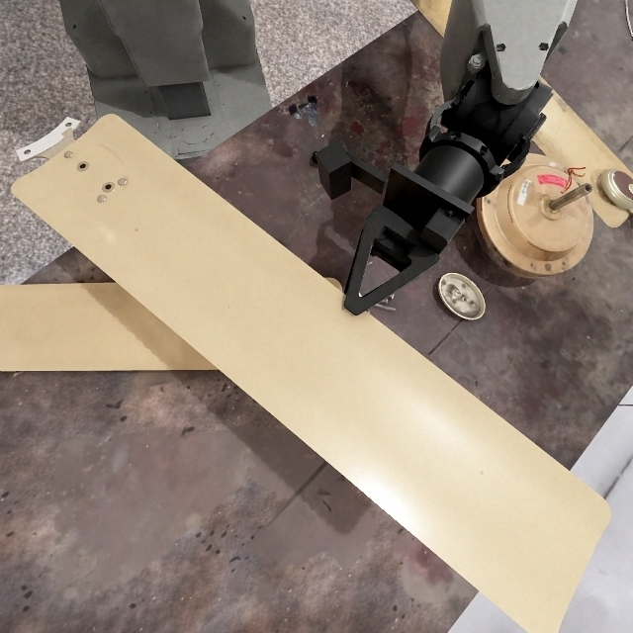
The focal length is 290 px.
Operator: Please tell me the depth of the round cream cap located at x=465, y=294 as seen from the camera. In cm, please.
Robot: Its depth is about 47.0 cm.
Operator: closest to cam between pixel x=158, y=166 and the tan motor housing located at x=542, y=210?
Robot: Looks like pixel x=158, y=166.
Operator: Find the depth of the beige fan blade located at x=138, y=234. In cm, please.
Robot: Looks like 27.8 cm.
Operator: What's the distance to pixel x=477, y=512 from the camera position in cm?
Robot: Estimated at 20.9 cm.
